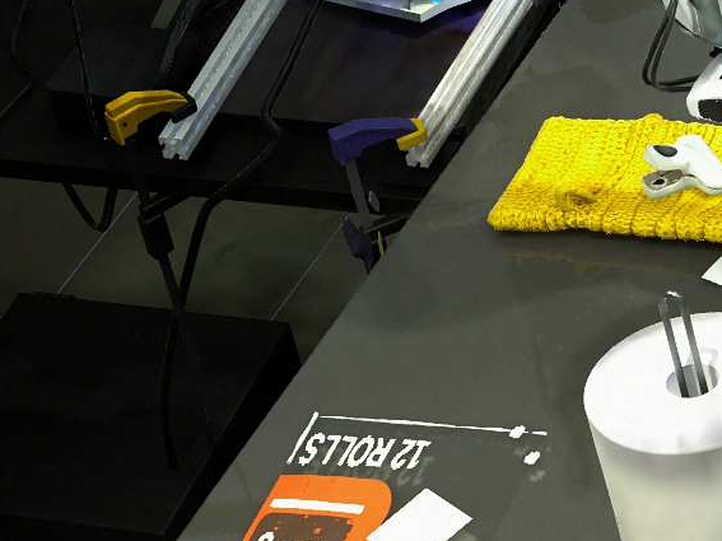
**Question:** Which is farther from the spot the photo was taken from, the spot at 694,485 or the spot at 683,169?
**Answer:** the spot at 683,169

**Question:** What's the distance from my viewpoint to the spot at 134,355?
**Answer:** 4.96 m

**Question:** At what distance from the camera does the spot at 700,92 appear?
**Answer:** 3.54 m

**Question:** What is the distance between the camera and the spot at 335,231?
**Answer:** 5.41 m

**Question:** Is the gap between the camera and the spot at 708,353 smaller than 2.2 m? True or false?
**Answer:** false

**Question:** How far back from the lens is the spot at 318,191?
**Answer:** 4.09 m

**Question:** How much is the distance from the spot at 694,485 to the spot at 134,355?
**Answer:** 1.79 m

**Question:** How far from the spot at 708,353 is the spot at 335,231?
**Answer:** 2.12 m

